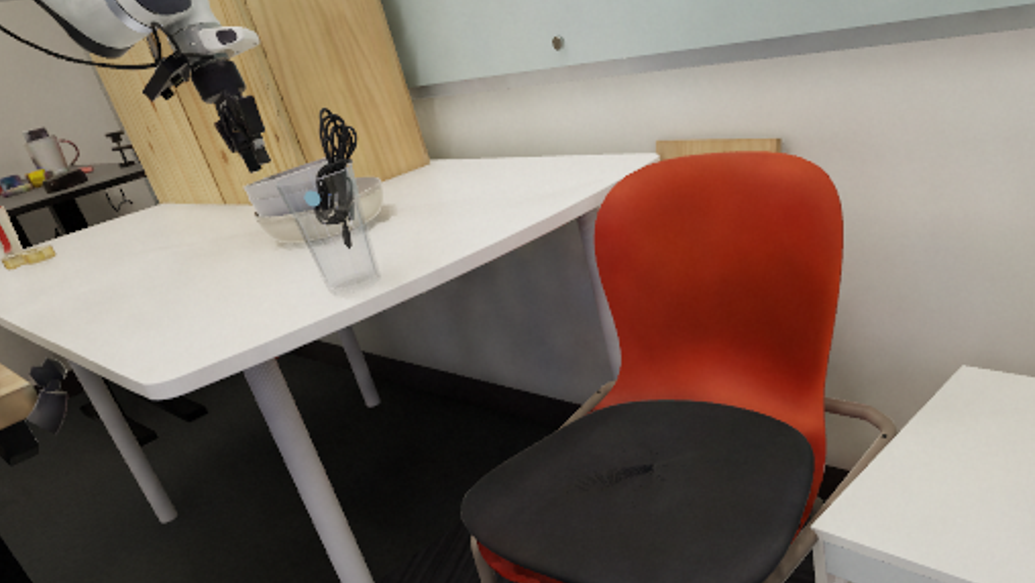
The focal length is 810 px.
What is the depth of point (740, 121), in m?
1.357
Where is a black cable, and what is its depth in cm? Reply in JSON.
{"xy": [347, 135], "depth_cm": 100.2}
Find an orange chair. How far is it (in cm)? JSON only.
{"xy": [726, 435], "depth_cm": 112.5}
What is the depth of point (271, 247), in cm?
138.1
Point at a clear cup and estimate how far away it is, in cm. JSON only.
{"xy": [331, 219], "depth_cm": 98.5}
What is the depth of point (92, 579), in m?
1.947
